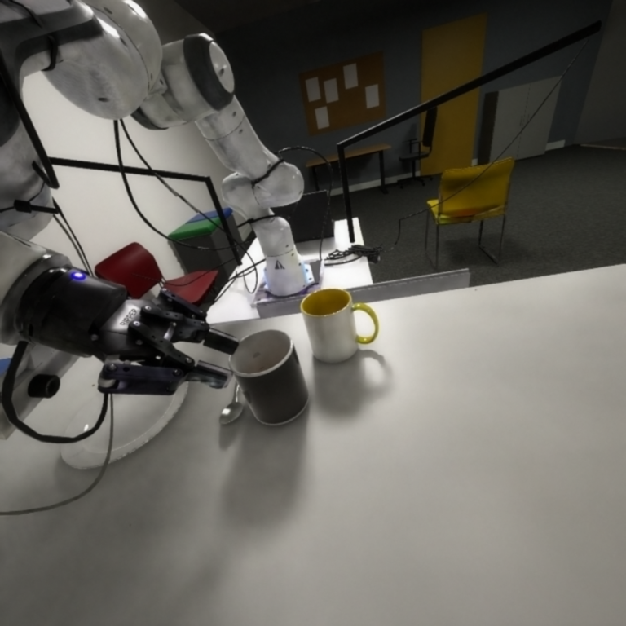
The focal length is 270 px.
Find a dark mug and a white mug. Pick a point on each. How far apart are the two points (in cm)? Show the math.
Dark mug: pixel (266, 381), depth: about 32.7 cm
White mug: pixel (336, 321), depth: about 40.7 cm
Offset in the image plane: about 11.4 cm
Depth offset = 40.7 - 32.7 = 8.0 cm
Straight-line distance = sqrt(offset in the image plane^2 + depth offset^2) = sqrt(11.4^2 + 8.0^2) = 13.9 cm
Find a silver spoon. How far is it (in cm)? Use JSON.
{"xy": [228, 417], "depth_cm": 39.6}
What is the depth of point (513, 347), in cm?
40.2
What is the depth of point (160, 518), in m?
0.308
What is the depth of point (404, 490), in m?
0.282
